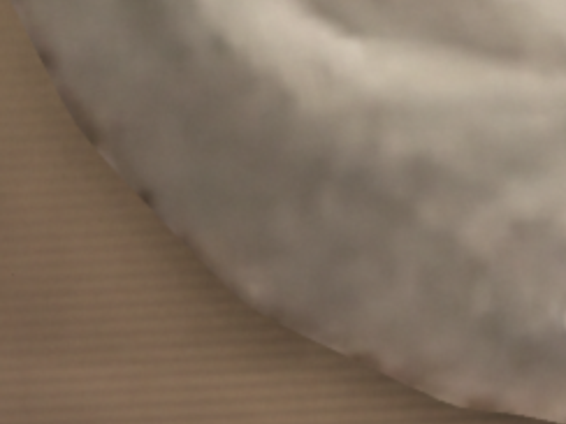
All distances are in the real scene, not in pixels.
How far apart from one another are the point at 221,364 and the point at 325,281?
3.5cm

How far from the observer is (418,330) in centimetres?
11.5

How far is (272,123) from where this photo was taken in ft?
0.361

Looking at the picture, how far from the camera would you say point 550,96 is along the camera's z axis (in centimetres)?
11.4

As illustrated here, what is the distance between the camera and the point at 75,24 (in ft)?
0.347

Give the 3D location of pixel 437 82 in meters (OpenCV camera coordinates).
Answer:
(0.017, -0.014, 0.115)

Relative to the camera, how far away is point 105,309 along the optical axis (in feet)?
0.476

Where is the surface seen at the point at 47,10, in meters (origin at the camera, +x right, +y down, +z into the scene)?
(-0.022, -0.019, 0.105)

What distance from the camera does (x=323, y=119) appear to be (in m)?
0.111

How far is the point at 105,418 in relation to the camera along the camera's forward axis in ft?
0.472

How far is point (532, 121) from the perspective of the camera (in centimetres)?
11.3

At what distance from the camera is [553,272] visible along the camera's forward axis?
12.0cm

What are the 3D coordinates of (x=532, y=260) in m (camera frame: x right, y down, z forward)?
(0.028, 0.005, 0.118)

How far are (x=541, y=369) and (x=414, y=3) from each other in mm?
45

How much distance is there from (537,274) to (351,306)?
0.023 m

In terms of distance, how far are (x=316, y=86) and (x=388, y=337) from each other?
0.091 ft

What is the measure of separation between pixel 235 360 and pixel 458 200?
44 mm
